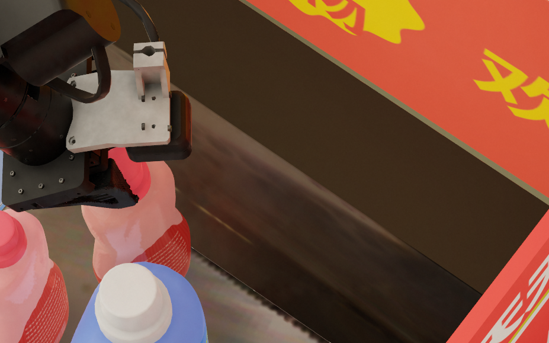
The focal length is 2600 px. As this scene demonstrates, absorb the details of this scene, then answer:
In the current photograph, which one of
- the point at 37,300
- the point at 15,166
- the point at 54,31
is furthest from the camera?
the point at 37,300

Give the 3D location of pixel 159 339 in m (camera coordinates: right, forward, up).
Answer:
(-0.079, 1.779, -0.115)

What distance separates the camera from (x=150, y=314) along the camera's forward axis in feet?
5.717

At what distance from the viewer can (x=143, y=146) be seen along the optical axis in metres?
1.656

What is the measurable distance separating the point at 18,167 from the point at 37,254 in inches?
4.16

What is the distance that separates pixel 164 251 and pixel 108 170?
0.181 meters

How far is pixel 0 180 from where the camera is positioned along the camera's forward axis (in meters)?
2.064

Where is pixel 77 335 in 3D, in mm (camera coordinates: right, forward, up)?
(-136, 1799, -113)

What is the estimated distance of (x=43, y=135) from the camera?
1.657 meters

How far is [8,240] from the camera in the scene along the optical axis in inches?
68.39

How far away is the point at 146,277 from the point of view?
1743 mm

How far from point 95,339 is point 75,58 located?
0.262m

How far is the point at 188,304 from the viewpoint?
1796 mm

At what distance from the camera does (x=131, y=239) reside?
70.94 inches

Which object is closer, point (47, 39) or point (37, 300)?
point (47, 39)

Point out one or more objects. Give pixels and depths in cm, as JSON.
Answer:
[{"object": "pink detergent bottle", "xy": [33, 330], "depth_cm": 184.7}]

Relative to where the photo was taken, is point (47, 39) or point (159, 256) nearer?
point (47, 39)

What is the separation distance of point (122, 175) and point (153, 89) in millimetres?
104
